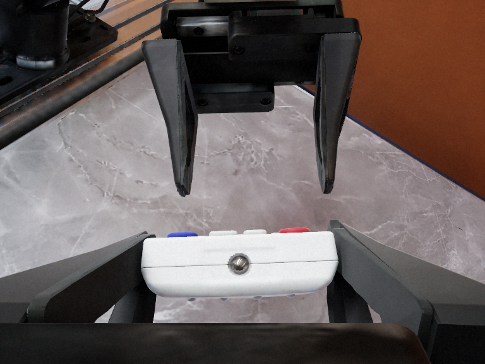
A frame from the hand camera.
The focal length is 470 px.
* **the white remote control at (x=168, y=258) length (metres):** 0.05
* **sensor-to-white remote control at (x=168, y=258) distance (metres):** 0.11
